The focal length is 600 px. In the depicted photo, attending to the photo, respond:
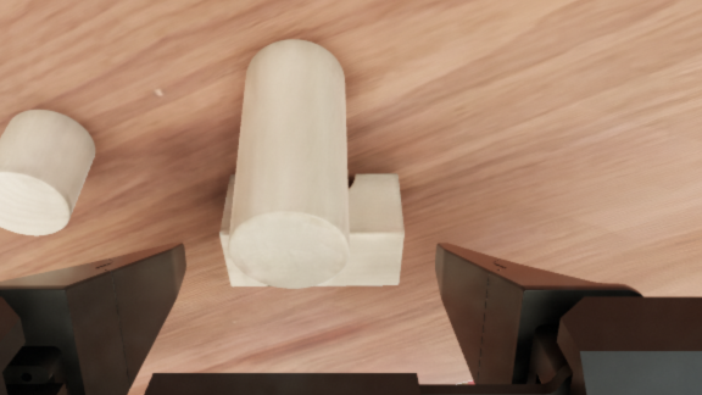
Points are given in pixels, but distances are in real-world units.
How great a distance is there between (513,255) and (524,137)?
0.066m

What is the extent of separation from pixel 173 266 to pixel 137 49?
0.225 feet

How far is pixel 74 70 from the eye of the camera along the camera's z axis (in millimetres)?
183

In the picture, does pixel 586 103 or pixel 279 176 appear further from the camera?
pixel 586 103

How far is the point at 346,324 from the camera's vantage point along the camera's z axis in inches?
11.47

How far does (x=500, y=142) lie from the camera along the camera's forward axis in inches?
8.21

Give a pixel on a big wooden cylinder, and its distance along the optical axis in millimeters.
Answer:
(300, 198), 146 millimeters

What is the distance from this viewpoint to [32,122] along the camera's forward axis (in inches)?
7.43

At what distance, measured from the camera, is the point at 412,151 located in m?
0.211

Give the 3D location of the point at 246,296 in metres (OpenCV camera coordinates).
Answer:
(-0.047, 0.045, 0.273)

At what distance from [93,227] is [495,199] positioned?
0.516 feet

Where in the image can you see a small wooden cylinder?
[14, 199]

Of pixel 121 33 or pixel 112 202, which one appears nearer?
pixel 121 33

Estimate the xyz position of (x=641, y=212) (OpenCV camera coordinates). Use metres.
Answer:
(0.113, 0.006, 0.237)

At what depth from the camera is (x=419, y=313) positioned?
0.936ft

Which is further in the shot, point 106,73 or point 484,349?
point 106,73

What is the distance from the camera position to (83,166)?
195 millimetres

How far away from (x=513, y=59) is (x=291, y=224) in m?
0.089

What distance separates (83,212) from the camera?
0.230 m
